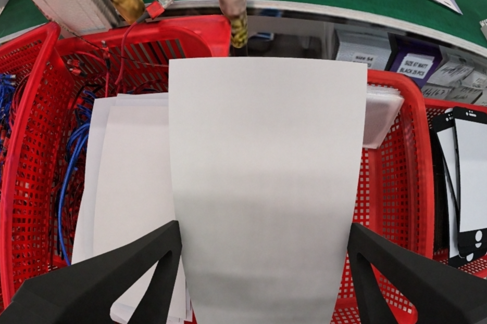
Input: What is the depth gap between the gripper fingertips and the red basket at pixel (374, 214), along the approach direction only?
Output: 150 mm
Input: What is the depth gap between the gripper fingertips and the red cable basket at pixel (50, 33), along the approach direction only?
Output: 94 mm
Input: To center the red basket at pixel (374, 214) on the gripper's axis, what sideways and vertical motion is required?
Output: 140 mm to the right; 113 mm down
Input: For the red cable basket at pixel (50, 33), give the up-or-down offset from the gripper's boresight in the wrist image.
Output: 117 mm up
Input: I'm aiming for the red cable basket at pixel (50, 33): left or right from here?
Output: left
